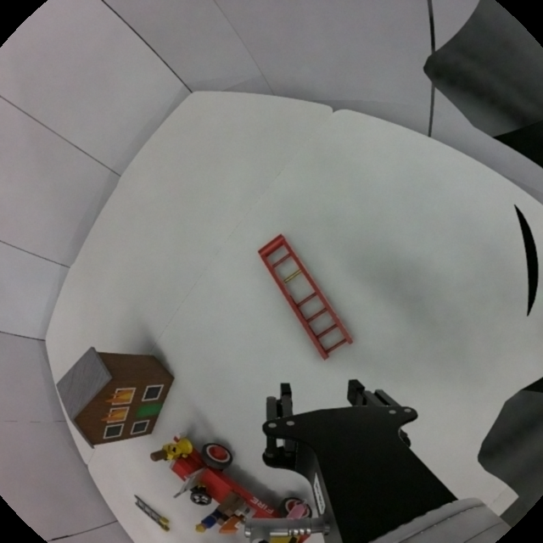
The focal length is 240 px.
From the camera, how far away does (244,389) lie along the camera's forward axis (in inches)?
12.43

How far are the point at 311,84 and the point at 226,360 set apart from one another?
546 mm

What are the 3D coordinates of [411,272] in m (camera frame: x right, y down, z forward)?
(0.174, 0.002, 0.269)

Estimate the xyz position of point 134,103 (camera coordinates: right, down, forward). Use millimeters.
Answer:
(-454, -558, 577)

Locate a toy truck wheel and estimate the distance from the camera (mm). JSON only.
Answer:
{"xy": [217, 460], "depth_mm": 260}

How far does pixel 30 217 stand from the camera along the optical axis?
0.506 metres

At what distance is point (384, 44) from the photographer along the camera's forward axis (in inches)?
8.14

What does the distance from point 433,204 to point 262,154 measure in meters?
0.314

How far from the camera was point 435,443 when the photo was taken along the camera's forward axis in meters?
0.193

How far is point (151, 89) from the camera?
0.585 metres

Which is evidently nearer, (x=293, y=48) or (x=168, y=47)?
(x=293, y=48)

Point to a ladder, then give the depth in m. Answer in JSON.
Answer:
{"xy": [309, 330], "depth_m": 0.285}

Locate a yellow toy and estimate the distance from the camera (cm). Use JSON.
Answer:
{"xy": [156, 455], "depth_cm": 21.0}

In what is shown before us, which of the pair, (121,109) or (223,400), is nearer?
(223,400)

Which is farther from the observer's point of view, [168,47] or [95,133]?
[95,133]

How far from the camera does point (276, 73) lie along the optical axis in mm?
422

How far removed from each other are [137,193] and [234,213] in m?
0.384

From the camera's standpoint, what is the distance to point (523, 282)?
19.3 cm

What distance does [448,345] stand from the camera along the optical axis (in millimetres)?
225

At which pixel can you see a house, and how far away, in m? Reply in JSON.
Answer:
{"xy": [118, 401], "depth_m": 0.275}

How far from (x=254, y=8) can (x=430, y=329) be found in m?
0.586
